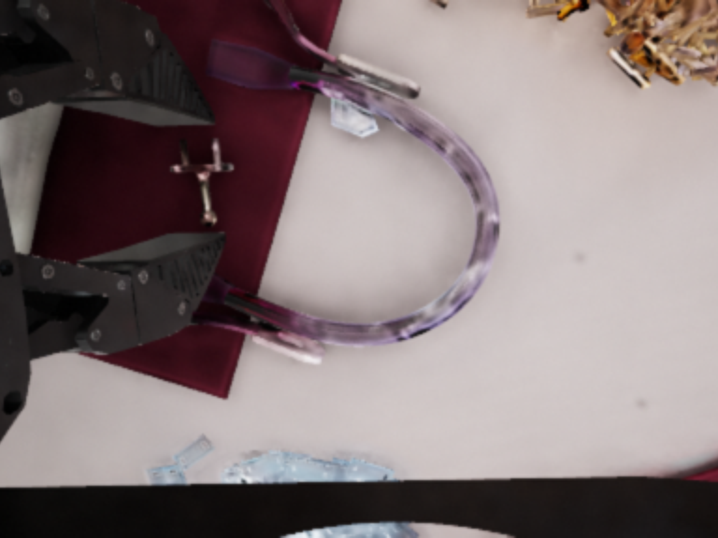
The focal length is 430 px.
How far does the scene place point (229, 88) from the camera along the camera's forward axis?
196mm

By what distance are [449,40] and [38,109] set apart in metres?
0.180

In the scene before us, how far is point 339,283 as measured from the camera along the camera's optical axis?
0.216m

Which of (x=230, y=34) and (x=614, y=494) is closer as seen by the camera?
(x=614, y=494)

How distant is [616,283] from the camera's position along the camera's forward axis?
0.679 ft

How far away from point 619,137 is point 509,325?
9.9cm

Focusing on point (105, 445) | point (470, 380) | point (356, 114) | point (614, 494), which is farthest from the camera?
point (105, 445)

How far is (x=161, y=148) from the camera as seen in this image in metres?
0.204

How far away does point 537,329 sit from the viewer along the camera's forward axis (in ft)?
0.704

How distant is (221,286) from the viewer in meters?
0.211

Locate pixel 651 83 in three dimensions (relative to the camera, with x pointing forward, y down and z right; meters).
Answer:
(0.182, -0.078, 0.123)

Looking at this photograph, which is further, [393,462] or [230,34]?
[393,462]

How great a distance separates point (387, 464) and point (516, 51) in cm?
21.3

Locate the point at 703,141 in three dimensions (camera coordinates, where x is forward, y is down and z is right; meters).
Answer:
(0.191, -0.057, 0.153)

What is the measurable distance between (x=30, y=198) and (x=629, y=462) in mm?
322

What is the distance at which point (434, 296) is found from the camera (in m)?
0.214

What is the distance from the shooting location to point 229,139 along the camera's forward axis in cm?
20.1

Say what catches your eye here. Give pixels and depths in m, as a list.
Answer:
- metal clasp (210, 219): 0.203 m
- small pale rectangular strip (195, 456): 0.241 m
